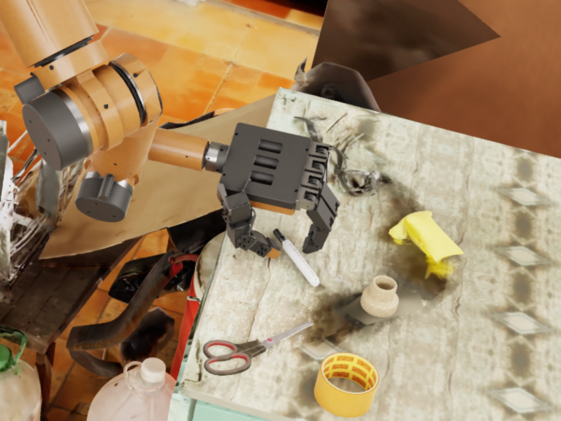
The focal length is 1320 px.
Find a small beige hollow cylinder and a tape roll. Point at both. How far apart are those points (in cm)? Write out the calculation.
Small beige hollow cylinder: at (373, 297), depth ≈ 198.5 cm
Tape roll: at (331, 368), depth ≈ 184.7 cm
Difference in the image plane ≈ 11.3 cm
Depth difference = 198.5 − 184.7 = 13.8 cm
Total distance = √(difference in the image plane² + depth difference²) = √(11.3² + 13.8²) = 17.8 cm
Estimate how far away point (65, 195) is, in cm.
258.5
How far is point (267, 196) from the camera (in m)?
1.953
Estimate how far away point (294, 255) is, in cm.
204.8
